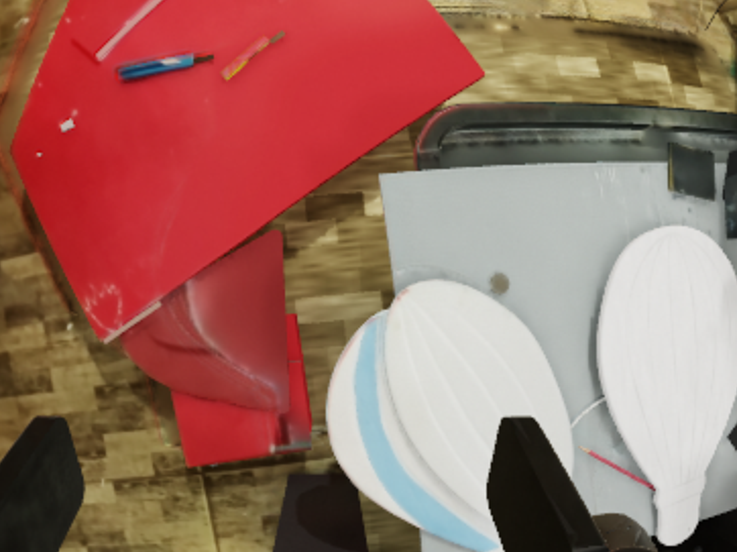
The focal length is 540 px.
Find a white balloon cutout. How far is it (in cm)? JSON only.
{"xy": [351, 414], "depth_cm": 55.3}
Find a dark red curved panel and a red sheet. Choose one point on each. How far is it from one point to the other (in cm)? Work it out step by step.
Dark red curved panel: at (227, 341), depth: about 93.1 cm
Red sheet: at (169, 170), depth: about 89.2 cm
Difference in the image plane: about 31.7 cm
Depth difference = 93.1 - 89.2 = 3.9 cm
Straight-line distance = sqrt(difference in the image plane^2 + depth difference^2) = sqrt(31.7^2 + 3.9^2) = 31.9 cm
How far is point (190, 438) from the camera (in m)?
0.954
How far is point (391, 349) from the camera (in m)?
0.540
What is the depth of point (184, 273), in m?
0.902
